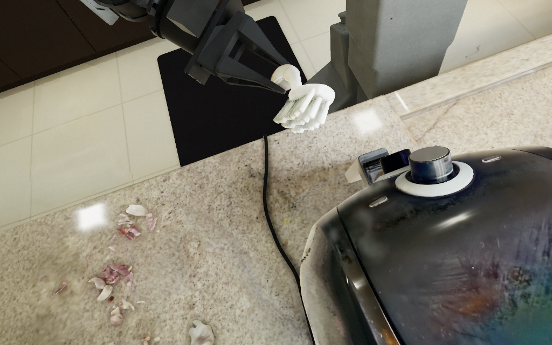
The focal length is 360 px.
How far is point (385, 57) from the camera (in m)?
0.735
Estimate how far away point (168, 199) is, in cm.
61.5
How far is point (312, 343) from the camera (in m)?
0.474
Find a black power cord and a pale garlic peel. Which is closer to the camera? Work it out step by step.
Black power cord: at (265, 175), depth ≈ 60.0 cm
Pale garlic peel: at (97, 281), depth ≈ 54.5 cm
Comparison: 54.5 < 60.0
Answer: pale garlic peel
